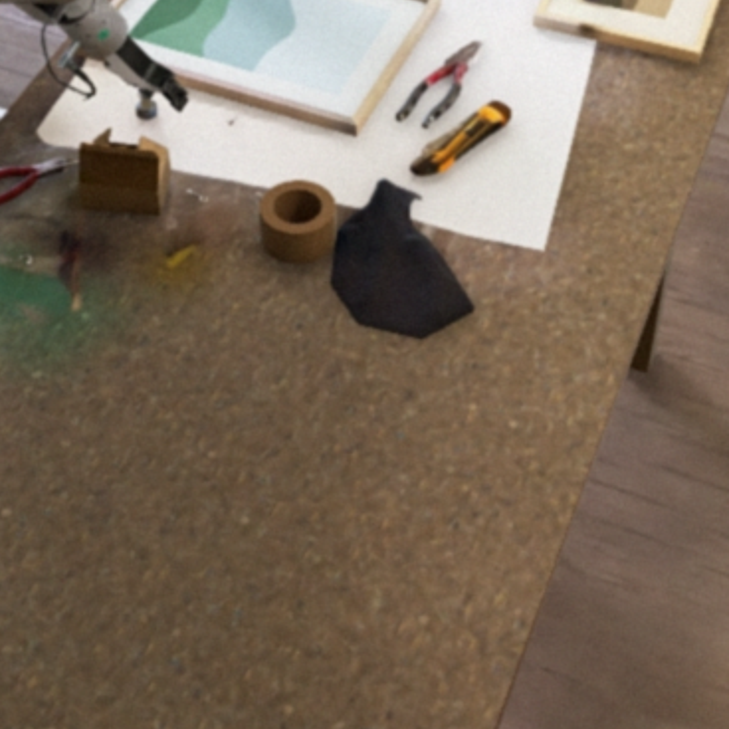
Q: Wider than 0.1ft? I mean the brown tape roll at <323, 234>. (yes/no)
A: Yes.
Q: Let me know the depth of the black cloth. [feet] A rough figure will do.
A: 6ft.
